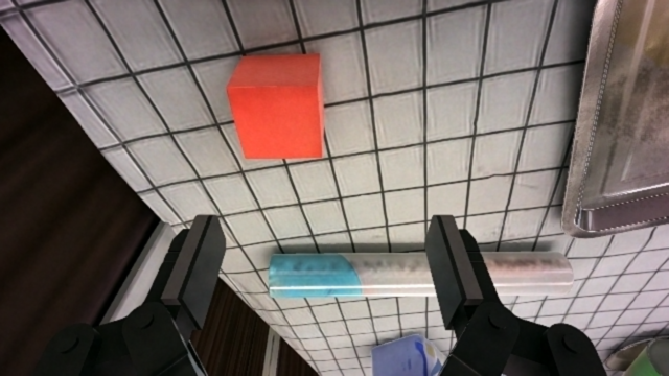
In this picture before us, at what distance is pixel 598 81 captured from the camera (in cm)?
20.5

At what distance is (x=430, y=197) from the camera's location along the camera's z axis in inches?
11.73

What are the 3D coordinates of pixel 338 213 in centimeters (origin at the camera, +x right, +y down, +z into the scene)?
(0.4, 2.4, 31.1)

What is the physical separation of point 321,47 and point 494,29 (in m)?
0.11

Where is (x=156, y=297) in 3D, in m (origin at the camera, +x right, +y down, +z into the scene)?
(-0.057, 0.035, 0.104)

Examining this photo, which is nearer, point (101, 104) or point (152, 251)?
point (101, 104)

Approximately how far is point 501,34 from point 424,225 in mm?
179

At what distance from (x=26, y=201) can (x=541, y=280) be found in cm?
43.7

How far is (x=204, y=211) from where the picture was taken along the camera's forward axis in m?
0.30

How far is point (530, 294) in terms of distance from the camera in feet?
1.07

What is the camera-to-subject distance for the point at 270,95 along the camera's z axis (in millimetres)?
179

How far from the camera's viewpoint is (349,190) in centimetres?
29.2

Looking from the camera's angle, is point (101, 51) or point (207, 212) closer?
point (101, 51)

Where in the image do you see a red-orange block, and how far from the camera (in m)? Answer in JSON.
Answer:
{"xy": [277, 86], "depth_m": 0.176}

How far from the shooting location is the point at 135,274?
265 mm

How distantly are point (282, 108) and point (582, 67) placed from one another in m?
0.20

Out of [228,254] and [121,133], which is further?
[228,254]

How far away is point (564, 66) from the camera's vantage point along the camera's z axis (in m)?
0.22
